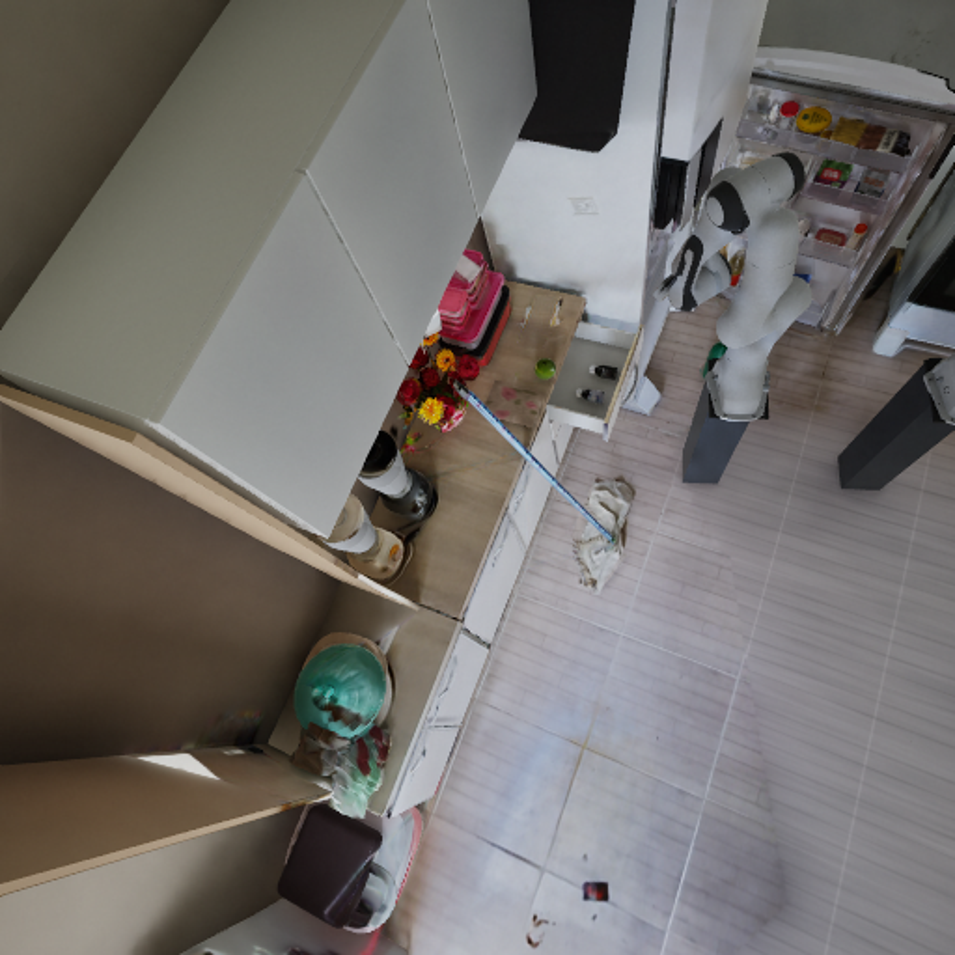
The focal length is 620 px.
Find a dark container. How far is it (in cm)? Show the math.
Location: (362, 834)
Edges: (292, 846), (397, 899)
Size in pixels = sqrt((397 - 292)^2 + (899 - 846)^2) = 118 px
Actual size ≈ 35.7 cm
Distance = focal length * actual size / size in pixels = 620 * 35.7 / 118 = 187.6 cm
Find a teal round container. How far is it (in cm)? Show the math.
Location: (332, 702)
Edges: (331, 731), (352, 634)
Size in pixels = sqrt((352 - 331)^2 + (731 - 634)^2) = 99 px
Actual size ≈ 26.3 cm
Distance = focal length * actual size / size in pixels = 620 * 26.3 / 99 = 164.7 cm
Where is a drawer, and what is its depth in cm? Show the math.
Location: (581, 359)
Edges: (578, 426), (617, 328)
Size in pixels = sqrt((617 - 578)^2 + (426 - 328)^2) = 105 px
Actual size ≈ 38.0 cm
Distance = focal length * actual size / size in pixels = 620 * 38.0 / 105 = 224.4 cm
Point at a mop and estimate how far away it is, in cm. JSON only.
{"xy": [599, 517], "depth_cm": 262.2}
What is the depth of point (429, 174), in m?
1.103
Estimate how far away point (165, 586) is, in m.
1.204
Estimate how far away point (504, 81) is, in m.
1.273
